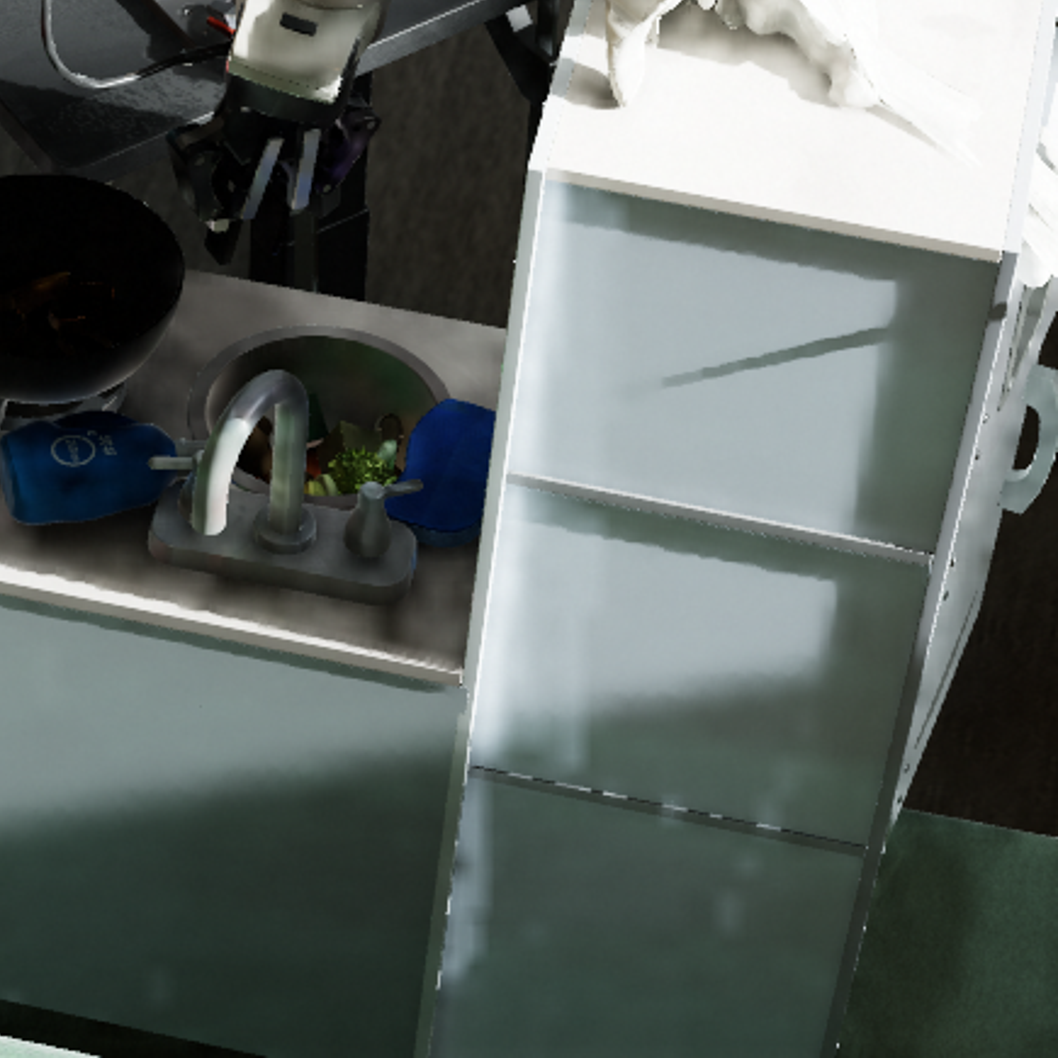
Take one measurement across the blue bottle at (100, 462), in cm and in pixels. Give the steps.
Actual size ~ 10.6 cm
Edge pixels: (0, 482), (174, 448)
Size in the image = sqrt((174 - 0)**2 + (482 - 448)**2) = 177 px
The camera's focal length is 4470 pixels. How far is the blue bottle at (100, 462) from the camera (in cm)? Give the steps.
Depth = focal length * actual size / size in the image = 4470 * 10.6 / 177 = 267.7 cm
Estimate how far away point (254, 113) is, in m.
2.56
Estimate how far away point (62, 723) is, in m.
2.70
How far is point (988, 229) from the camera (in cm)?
230.0
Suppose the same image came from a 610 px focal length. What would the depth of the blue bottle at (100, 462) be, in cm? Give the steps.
Depth = focal length * actual size / size in the image = 610 * 10.6 / 177 = 36.5 cm
